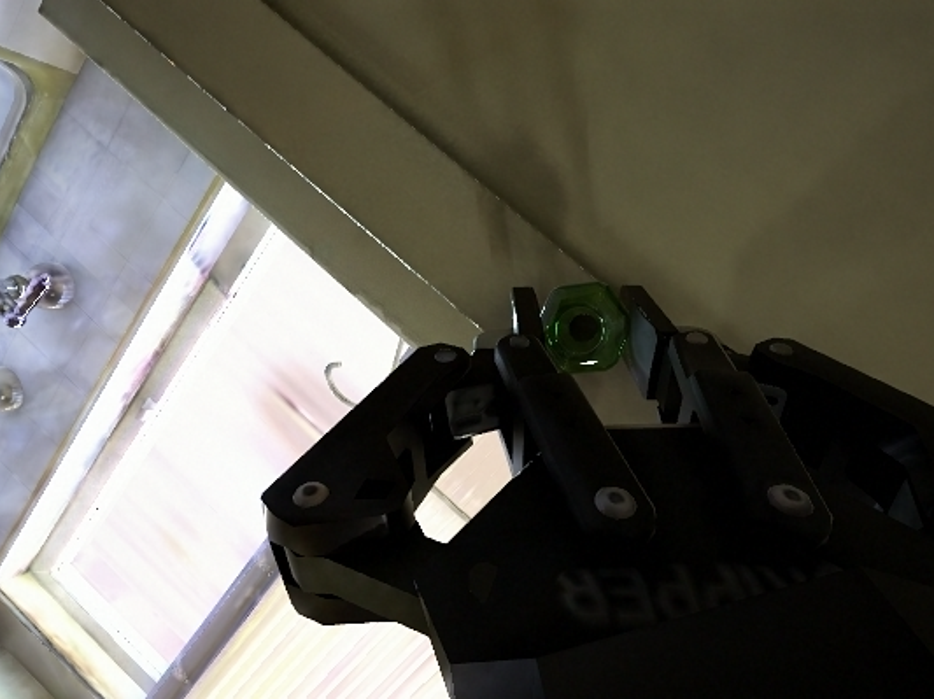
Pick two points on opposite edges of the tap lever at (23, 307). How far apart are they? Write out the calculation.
Physical size ≈ 8.3 cm
Endpoints: (10, 327), (47, 275)
Size in the image = √((47 − 10)² + (327 − 275)²) = 64 px
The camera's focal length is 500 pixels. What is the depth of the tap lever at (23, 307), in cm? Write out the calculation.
Distance from the camera = focal length × physical size ÷ size in the image = 500 × 8.3 ÷ 64 = 64.8 cm
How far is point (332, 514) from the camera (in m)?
0.076
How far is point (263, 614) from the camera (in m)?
0.758
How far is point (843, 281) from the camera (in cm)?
18.2
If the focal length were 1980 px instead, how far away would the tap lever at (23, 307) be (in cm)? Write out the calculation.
Distance from the camera = focal length × physical size ÷ size in the image = 1980 × 8.3 ÷ 64 = 256.8 cm
